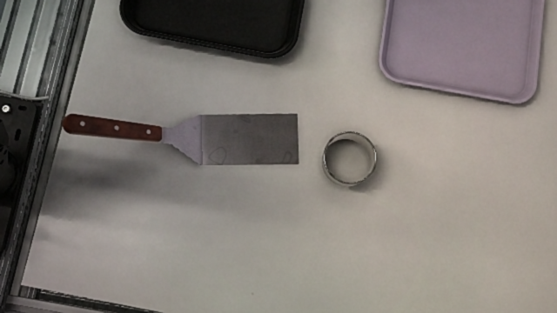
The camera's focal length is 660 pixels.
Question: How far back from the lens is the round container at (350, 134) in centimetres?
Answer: 86 cm

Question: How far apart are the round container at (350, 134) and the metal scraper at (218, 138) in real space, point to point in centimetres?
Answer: 17 cm

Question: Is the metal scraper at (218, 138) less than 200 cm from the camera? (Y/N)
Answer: Y

